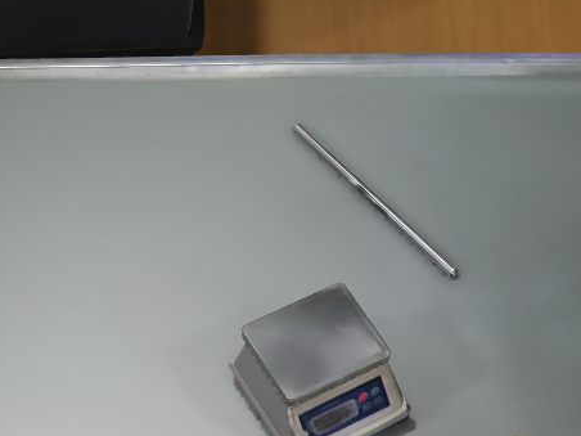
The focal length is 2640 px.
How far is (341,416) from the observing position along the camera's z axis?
4.46 meters

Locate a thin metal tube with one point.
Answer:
(424,243)

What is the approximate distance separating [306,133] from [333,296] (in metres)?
0.47

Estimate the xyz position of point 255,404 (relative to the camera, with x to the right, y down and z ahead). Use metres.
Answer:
(-0.061, 0.319, 4.517)

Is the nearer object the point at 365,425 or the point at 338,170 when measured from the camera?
the point at 365,425

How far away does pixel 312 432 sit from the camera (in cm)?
444.8

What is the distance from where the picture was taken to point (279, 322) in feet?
14.71

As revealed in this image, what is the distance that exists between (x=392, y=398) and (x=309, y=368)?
168mm

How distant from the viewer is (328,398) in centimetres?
444.5

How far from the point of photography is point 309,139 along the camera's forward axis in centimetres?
487.5

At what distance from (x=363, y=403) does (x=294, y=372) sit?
0.453 feet

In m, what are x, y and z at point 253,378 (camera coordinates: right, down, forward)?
(-0.062, 0.274, 4.498)

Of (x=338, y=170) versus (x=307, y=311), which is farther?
(x=338, y=170)

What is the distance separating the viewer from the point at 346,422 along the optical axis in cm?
447.2

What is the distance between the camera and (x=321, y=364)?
4.44 metres

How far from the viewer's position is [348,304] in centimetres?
450.9

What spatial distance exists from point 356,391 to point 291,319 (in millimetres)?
166

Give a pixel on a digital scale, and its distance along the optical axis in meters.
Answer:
(328, 383), 4.415 meters
